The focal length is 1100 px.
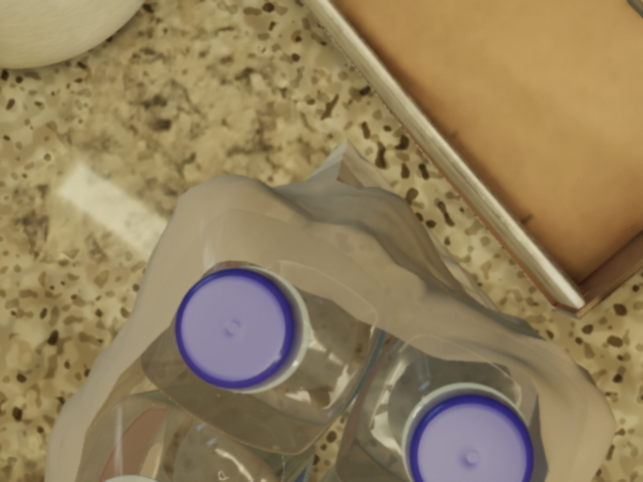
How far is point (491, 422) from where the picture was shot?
0.26 metres

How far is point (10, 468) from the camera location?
44.6 cm

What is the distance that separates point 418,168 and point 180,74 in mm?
106

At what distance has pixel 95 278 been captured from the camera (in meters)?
0.45

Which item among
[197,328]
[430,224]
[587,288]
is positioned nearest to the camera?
[197,328]

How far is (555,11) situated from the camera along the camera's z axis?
1.451ft

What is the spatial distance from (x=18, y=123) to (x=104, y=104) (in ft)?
0.12

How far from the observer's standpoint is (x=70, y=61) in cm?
45.9

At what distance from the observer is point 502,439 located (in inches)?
10.08

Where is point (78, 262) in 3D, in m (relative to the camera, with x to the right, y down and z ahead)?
(-0.100, 0.009, 0.451)

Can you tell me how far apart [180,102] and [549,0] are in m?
0.16

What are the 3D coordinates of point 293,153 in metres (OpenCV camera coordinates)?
(-0.011, -0.036, 0.448)

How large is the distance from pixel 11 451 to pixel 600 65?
28.4 cm

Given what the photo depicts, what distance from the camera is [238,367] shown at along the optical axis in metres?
0.26

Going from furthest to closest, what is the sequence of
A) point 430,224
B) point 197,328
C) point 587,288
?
1. point 430,224
2. point 587,288
3. point 197,328

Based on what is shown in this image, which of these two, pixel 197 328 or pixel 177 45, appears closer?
pixel 197 328

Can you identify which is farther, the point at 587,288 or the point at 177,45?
the point at 177,45

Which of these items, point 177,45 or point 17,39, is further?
point 177,45

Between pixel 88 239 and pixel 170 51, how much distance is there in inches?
3.35

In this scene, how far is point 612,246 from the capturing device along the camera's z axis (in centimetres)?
43.2

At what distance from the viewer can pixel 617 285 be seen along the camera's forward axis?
1.289 feet

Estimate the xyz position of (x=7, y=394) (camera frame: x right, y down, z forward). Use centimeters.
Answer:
(-12.8, 6.3, 44.9)

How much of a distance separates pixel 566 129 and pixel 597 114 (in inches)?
0.53
